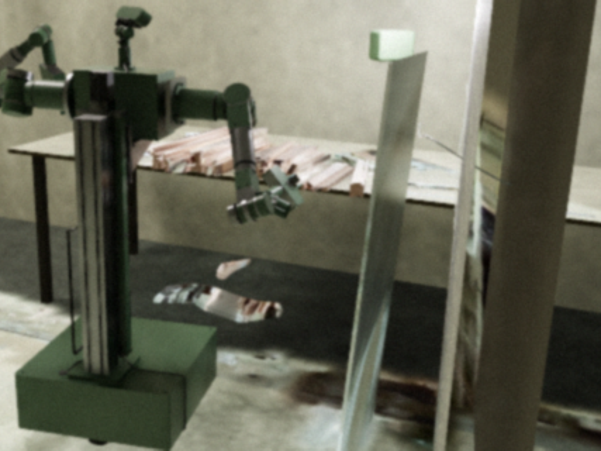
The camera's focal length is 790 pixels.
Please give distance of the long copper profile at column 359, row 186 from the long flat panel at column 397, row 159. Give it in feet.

~1.7 ft.

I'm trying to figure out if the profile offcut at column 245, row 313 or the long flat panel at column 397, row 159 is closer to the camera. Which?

The long flat panel.

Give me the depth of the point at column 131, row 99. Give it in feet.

~7.8 ft.

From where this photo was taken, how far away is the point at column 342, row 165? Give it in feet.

~10.2 ft.

